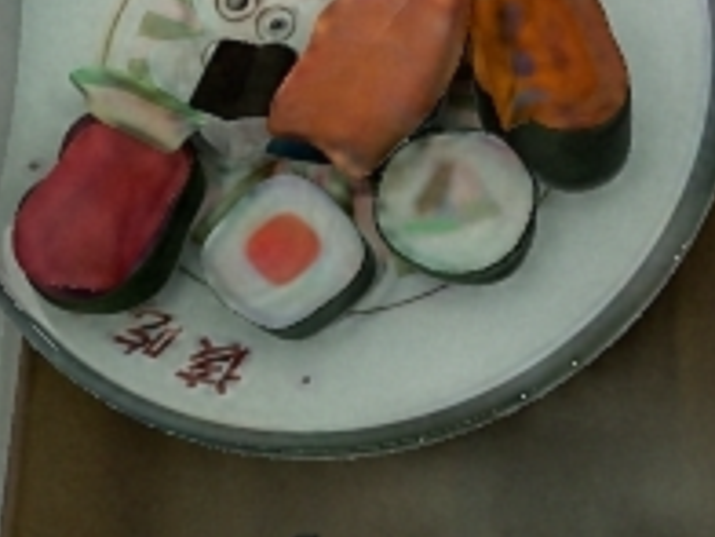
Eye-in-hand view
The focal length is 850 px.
The sushi roll at x=479, y=224 — depth in cm? Reply in plain English.

The distance from the camera to the sushi roll at x=479, y=224 is 18.6 cm.

Depth estimate for the shrimp sushi at x=341, y=78, please. (in cm) Reply in plain English.

Along the camera's viewing axis, the shrimp sushi at x=341, y=78 is 19.4 cm out.

Give an estimate of the distance between the red tuna sushi at x=118, y=217 and the surface at x=209, y=115. (in cm) Reply in plain English.

distance from the red tuna sushi at x=118, y=217 to the surface at x=209, y=115 is roughly 3.2 cm

